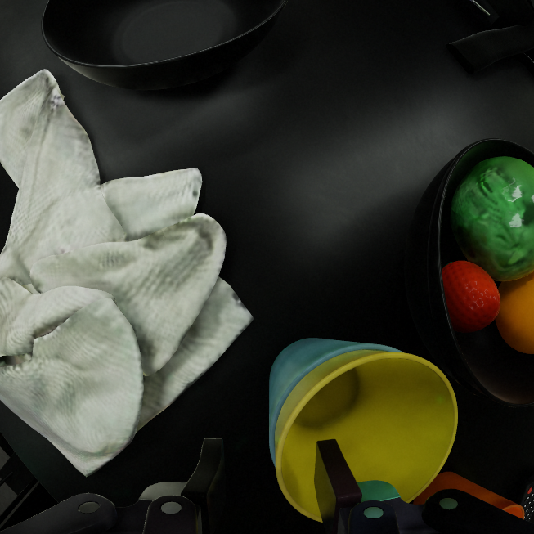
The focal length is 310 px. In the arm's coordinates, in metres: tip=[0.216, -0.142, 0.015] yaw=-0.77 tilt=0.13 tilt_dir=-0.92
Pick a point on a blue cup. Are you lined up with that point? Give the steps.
Blue cup: at (288, 378)
Spot straight below the gripper: (250, 383)
Gap right in the image ≈ 0.011 m
Gap up in the image ≈ 0.027 m
Image right, in the arm's axes = (cos(yaw), sin(yaw)) = (cos(-0.77), sin(-0.77)) = (0.718, -0.696)
Image up, in the arm's axes = (-sin(yaw), cos(yaw)) = (0.696, 0.718)
Move = gap right * image right + gap up * image up = 0.011 * (0.718, -0.696) + 0.027 * (0.696, 0.718) = (0.027, 0.012) m
Goal = tip + move = (0.216, -0.142) + (0.027, 0.012) = (0.243, -0.130) m
Length of the move = sqrt(0.027^2 + 0.012^2) = 0.030 m
Lined up (within 0.02 m)? 0.030 >= 0.02, so no
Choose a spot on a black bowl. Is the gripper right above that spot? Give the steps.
Black bowl: at (415, 288)
Spot straight below the gripper: (250, 383)
Gap right in the image ≈ 0.087 m
Gap up in the image ≈ 0.064 m
Image right, in the arm's axes = (cos(yaw), sin(yaw)) = (cos(-0.77), sin(-0.77)) = (0.718, -0.696)
Image up, in the arm's axes = (-sin(yaw), cos(yaw)) = (0.696, 0.718)
Move = gap right * image right + gap up * image up = 0.087 * (0.718, -0.696) + 0.064 * (0.696, 0.718) = (0.107, -0.015) m
Goal = tip + move = (0.216, -0.142) + (0.107, -0.015) = (0.323, -0.157) m
Length of the move = sqrt(0.107^2 + (-0.015)^2) = 0.108 m
Lined up (within 0.02 m)? 0.108 >= 0.02, so no
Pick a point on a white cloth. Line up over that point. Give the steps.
White cloth: at (153, 307)
Spot straight below the gripper: (250, 383)
Gap right in the image ≈ -0.055 m
Gap up in the image ≈ 0.054 m
Image right, in the arm's axes = (cos(yaw), sin(yaw)) = (cos(-0.77), sin(-0.77)) = (0.718, -0.696)
Image up, in the arm's axes = (-sin(yaw), cos(yaw)) = (0.696, 0.718)
Move = gap right * image right + gap up * image up = -0.055 * (0.718, -0.696) + 0.054 * (0.696, 0.718) = (-0.002, 0.077) m
Goal = tip + move = (0.216, -0.142) + (-0.002, 0.077) = (0.214, -0.065) m
Length of the move = sqrt((-0.002)^2 + 0.077^2) = 0.077 m
Lined up before the move (within 0.02 m)? 0.077 >= 0.02, so no
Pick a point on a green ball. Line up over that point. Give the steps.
Green ball: at (491, 195)
Spot straight below the gripper: (250, 383)
Gap right in the image ≈ 0.130 m
Gap up in the image ≈ 0.116 m
Image right, in the arm's axes = (cos(yaw), sin(yaw)) = (cos(-0.77), sin(-0.77)) = (0.718, -0.696)
Image up, in the arm's axes = (-sin(yaw), cos(yaw)) = (0.696, 0.718)
Move = gap right * image right + gap up * image up = 0.130 * (0.718, -0.696) + 0.116 * (0.696, 0.718) = (0.174, -0.007) m
Goal = tip + move = (0.216, -0.142) + (0.174, -0.007) = (0.390, -0.149) m
Length of the move = sqrt(0.174^2 + (-0.007)^2) = 0.174 m
Lined up before the move (within 0.02 m)? 0.174 >= 0.02, so no
